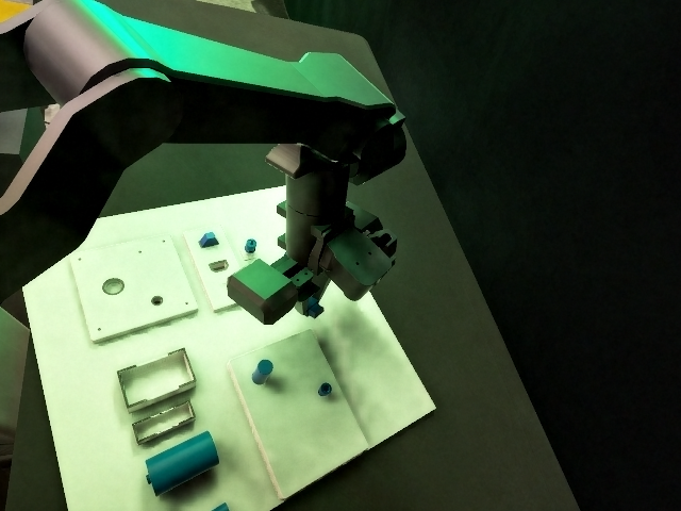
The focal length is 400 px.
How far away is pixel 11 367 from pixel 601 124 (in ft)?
3.736

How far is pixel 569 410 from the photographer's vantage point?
0.909 m

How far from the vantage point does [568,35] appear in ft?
2.839

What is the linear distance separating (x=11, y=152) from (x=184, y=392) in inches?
15.31

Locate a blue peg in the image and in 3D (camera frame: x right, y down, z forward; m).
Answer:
(256, 377), at (-0.089, 0.129, 0.426)

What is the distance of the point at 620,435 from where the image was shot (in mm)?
809

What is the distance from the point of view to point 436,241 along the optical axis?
0.682m

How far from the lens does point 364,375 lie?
1.644 feet

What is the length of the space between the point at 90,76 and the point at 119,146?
0.088 ft

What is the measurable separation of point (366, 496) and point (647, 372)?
25.21 inches

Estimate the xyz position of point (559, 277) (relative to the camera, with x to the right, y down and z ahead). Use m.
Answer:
(0.498, 0.050, 0.915)

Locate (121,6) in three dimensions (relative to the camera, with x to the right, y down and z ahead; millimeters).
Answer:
(-404, -459, 742)

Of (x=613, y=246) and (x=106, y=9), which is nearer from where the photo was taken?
(x=106, y=9)

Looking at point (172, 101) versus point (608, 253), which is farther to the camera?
point (608, 253)

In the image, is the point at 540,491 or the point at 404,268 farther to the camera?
the point at 404,268

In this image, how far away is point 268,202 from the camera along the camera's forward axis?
59.9 cm

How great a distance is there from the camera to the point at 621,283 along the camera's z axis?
79.4 cm

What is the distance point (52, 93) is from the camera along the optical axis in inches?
5.67

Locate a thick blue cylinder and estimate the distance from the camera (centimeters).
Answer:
(175, 459), 36.3 centimeters
